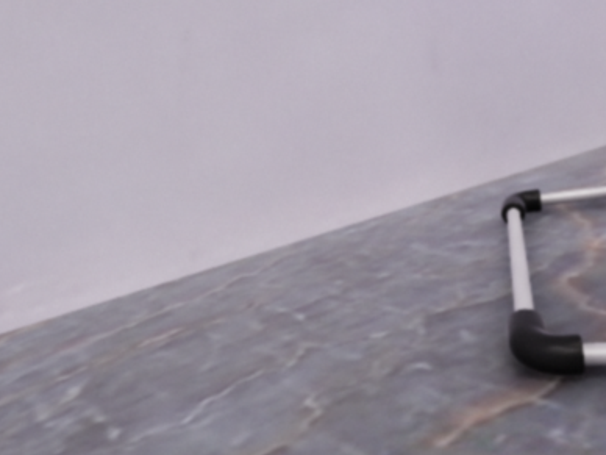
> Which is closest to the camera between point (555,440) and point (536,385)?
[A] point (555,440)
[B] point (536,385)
[A] point (555,440)
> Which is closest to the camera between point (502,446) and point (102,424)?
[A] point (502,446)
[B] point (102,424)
[A] point (502,446)
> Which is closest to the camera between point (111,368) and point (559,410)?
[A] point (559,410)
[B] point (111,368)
[A] point (559,410)
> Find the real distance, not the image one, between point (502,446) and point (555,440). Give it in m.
0.011 m.
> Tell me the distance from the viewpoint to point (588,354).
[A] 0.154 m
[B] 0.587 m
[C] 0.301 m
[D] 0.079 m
[A] 0.154 m
